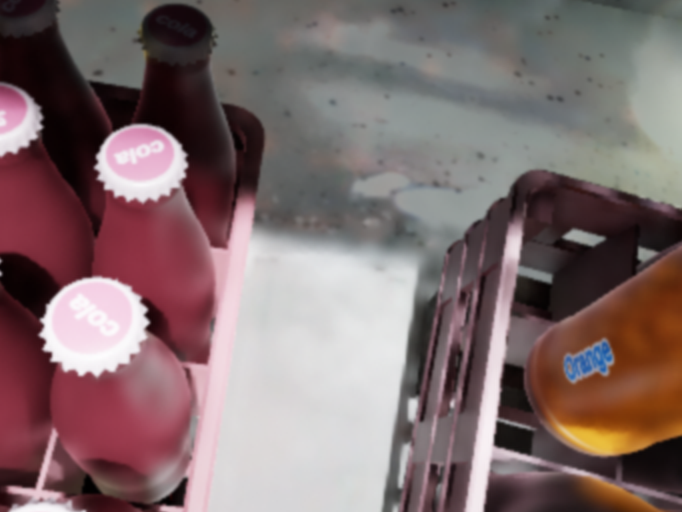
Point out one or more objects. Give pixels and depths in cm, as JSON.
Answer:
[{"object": "crate bottle", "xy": [99, 369], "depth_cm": 17.4}, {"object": "orange drink bottle", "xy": [653, 333], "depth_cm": 19.8}]

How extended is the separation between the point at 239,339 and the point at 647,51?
1.645 feet

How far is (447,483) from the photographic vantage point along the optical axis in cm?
28.9

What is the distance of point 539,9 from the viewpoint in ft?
2.116

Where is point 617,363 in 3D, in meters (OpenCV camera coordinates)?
(0.089, 0.035, 0.215)

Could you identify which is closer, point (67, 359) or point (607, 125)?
point (67, 359)

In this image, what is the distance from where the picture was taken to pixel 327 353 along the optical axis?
0.427 metres

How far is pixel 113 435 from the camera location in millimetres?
215

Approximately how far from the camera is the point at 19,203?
0.732ft

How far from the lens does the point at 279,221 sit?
468mm

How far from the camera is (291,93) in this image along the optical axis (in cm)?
53.0

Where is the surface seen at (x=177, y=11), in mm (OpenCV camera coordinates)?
(-63, -95, 239)

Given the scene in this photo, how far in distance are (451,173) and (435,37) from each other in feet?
0.511

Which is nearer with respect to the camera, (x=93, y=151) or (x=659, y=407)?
(x=659, y=407)

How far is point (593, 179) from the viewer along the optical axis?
549mm

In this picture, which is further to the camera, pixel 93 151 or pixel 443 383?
pixel 443 383

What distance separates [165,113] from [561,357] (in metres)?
0.183

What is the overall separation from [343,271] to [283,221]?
0.058 metres
